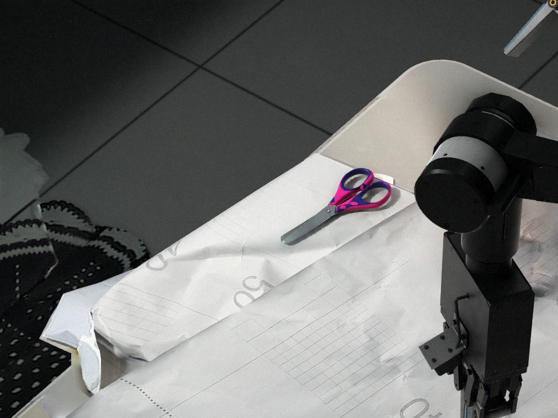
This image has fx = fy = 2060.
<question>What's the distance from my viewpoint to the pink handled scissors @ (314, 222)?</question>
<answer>2.0 m from the camera.</answer>
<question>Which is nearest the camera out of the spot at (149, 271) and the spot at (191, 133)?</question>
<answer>The spot at (149, 271) sits closer.</answer>
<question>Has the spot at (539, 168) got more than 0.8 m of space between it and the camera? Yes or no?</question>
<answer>yes</answer>
